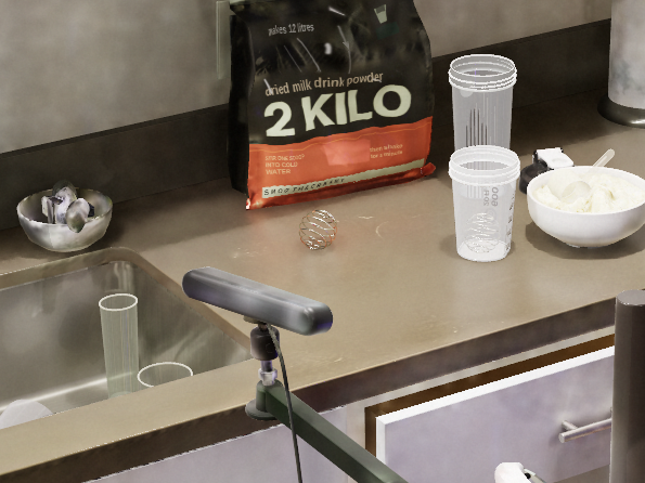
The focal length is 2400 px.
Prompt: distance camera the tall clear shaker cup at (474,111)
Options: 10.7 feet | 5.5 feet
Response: 10.7 feet

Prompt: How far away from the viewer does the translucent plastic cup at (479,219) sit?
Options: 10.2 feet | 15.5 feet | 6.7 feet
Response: 10.2 feet

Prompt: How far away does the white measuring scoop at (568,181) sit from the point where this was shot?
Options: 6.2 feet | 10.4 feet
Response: 10.4 feet

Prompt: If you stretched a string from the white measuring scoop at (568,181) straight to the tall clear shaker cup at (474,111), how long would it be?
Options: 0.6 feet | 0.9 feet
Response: 0.6 feet

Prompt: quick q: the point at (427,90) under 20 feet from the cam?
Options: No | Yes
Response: Yes

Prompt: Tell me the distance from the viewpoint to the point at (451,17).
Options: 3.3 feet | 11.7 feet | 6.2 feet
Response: 11.7 feet

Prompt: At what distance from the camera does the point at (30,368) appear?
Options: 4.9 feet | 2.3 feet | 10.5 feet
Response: 10.5 feet

